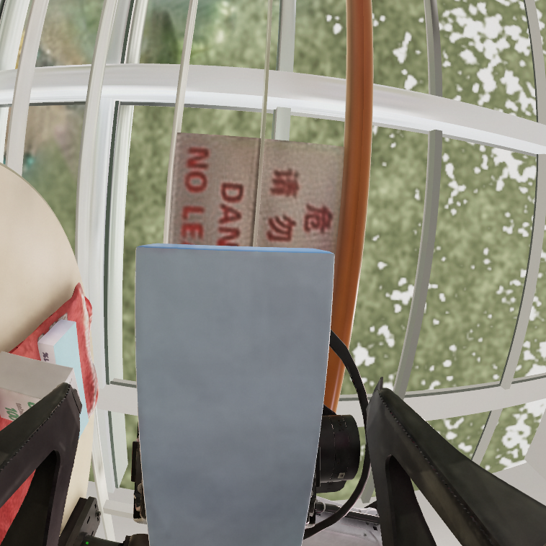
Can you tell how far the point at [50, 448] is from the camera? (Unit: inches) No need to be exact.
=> That's 3 in.
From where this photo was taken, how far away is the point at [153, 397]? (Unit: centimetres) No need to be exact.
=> Looks like 9 cm.
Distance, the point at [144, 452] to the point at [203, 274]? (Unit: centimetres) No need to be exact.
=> Around 5 cm, point to point.
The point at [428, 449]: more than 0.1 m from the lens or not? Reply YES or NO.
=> NO
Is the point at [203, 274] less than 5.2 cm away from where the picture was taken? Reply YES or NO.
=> NO
